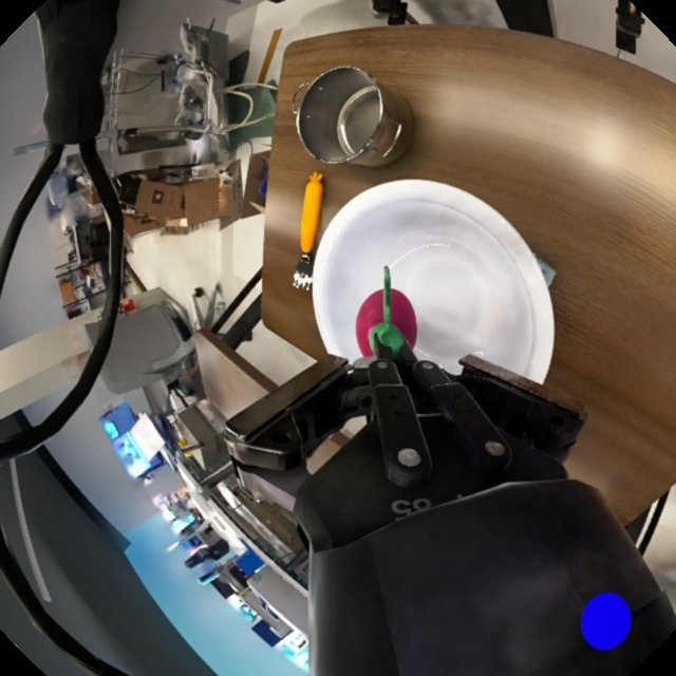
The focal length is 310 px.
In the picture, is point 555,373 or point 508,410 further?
point 555,373

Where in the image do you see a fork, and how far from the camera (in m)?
[311, 191], 0.327 m

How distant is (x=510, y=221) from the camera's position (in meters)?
0.22

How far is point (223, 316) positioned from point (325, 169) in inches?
10.12

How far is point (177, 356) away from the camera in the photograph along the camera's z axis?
5.854 ft

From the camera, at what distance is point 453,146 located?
0.23m

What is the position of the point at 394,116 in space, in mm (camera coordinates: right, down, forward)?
(48, -187, 210)

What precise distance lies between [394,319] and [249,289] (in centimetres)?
32.5

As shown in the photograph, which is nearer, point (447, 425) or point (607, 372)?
point (447, 425)

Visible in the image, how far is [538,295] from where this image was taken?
14.9 cm

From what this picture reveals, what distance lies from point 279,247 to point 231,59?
1.64m

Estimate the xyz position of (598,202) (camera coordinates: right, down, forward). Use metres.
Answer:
(0.208, -0.108, 0.166)

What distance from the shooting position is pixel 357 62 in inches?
9.34

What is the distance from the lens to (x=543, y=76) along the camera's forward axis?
146mm

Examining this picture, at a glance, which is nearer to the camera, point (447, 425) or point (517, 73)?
point (447, 425)

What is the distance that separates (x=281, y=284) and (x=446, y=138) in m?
0.30

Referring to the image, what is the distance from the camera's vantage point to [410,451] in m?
0.07

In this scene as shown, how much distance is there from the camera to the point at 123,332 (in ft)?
5.02

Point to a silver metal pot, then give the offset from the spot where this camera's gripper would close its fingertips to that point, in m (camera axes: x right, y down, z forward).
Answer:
[364, 112], offset (0.000, -0.242, 0.087)
